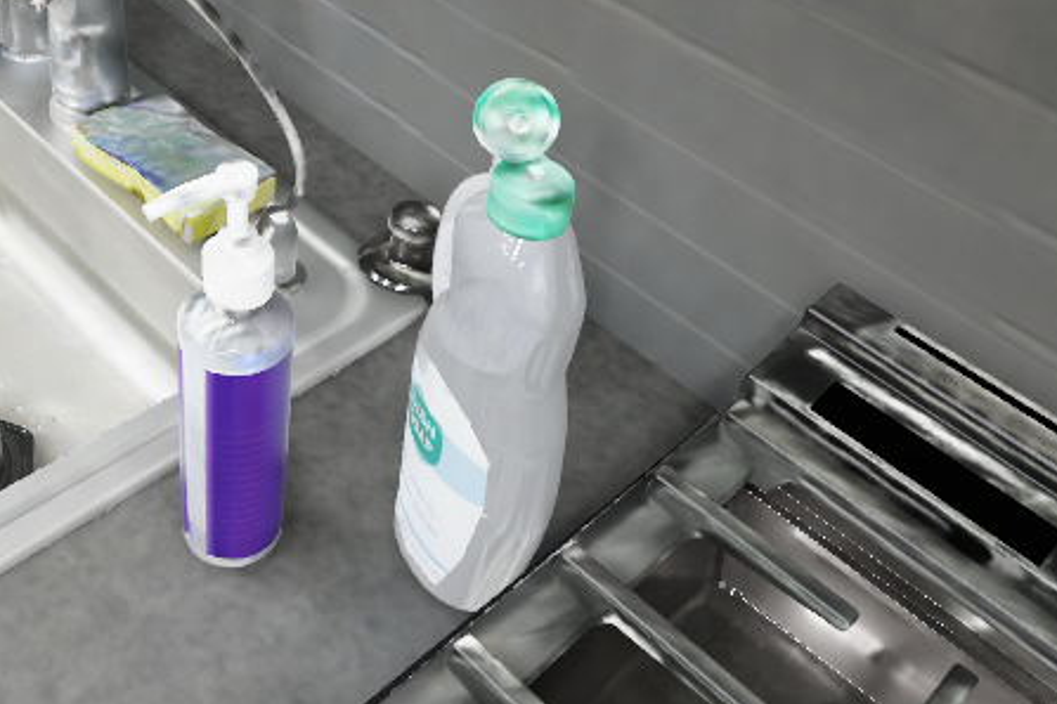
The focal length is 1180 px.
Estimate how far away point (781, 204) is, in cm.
56.4
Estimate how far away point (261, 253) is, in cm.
44.5
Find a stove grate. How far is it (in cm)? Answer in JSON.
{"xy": [722, 464], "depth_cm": 50.2}
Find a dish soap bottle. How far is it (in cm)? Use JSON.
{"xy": [459, 412], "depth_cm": 46.3}
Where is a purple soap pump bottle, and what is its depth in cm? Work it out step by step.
Location: (230, 483)
Edges: (179, 426), (287, 426)
Span in the image = 287 - 179 = 108 px
True span ≈ 4.5 cm
Depth = focal length · true span / span in the image = 1180 · 4.5 / 108 = 49.2 cm
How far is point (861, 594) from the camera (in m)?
0.48
